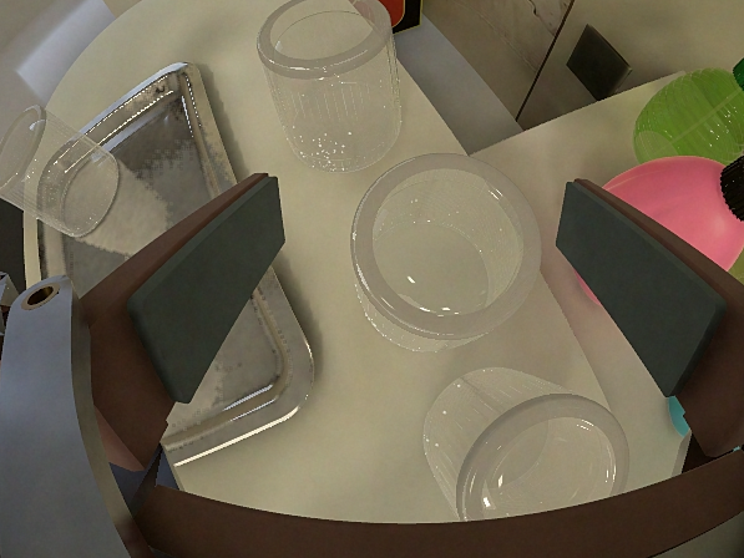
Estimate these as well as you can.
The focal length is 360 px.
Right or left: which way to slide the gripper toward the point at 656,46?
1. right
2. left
1
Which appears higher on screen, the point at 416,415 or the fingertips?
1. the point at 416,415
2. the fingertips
2
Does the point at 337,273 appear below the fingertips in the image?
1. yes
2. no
1
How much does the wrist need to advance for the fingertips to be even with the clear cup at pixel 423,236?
13 millimeters
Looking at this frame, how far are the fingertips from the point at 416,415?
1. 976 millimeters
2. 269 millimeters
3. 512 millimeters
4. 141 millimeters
4
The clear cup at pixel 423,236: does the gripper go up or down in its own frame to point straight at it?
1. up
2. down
2
